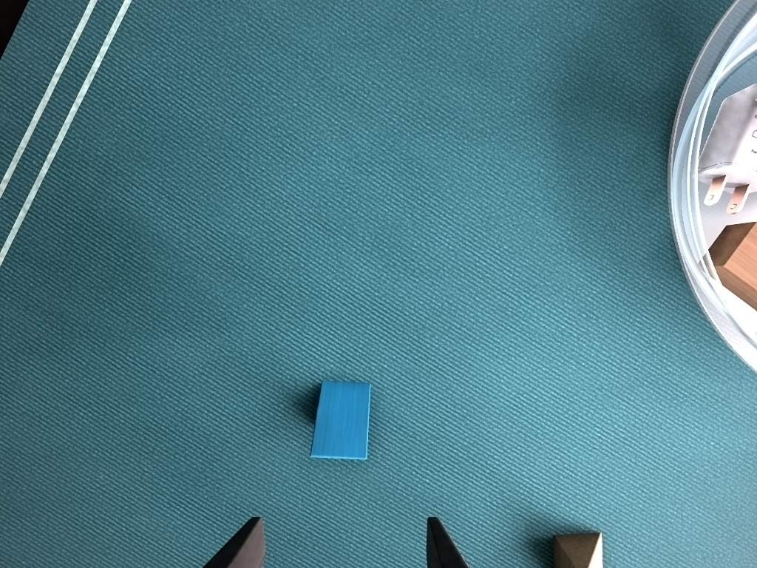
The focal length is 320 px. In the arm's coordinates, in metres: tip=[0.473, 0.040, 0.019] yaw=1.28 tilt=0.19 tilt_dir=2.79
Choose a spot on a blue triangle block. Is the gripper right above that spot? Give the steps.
Blue triangle block: pixel (349, 409)
Where the gripper would land: (357, 425)
Error right in the picture ≈ -0.005 m
Error up in the picture ≈ 0.006 m
Picture right, in the arm's axes = (cos(yaw), sin(yaw)) = (cos(1.28), sin(1.28)) = (0.287, 0.958)
Picture up, in the arm's axes = (-sin(yaw), cos(yaw)) = (-0.958, 0.287)
Move = error right × picture right + error up × picture up = -0.005 × (0.287, 0.958) + 0.006 × (-0.958, 0.287) = (-0.007, -0.003) m
Target = tip + move = (0.473, 0.040) + (-0.007, -0.003) = (0.466, 0.037) m
Length of the move = √((-0.007)² + (-0.003)²) = 0.008 m
Lined up (within 0.02 m)? 0.008 < 0.02, so yes
